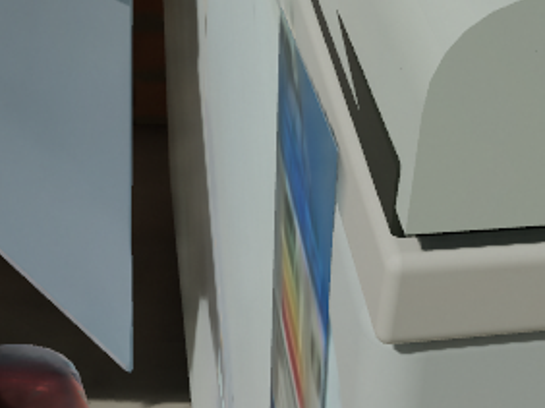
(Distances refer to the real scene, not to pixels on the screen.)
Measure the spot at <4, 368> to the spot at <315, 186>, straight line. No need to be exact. 0.43 m
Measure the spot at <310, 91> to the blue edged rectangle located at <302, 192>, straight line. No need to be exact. 0.03 m
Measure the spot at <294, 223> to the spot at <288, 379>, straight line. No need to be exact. 0.06 m
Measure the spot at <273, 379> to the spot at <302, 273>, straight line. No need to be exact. 0.10 m
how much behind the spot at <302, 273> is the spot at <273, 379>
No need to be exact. 0.09 m
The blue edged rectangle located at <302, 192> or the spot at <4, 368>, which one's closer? the blue edged rectangle located at <302, 192>
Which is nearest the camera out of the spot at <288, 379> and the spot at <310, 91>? the spot at <310, 91>
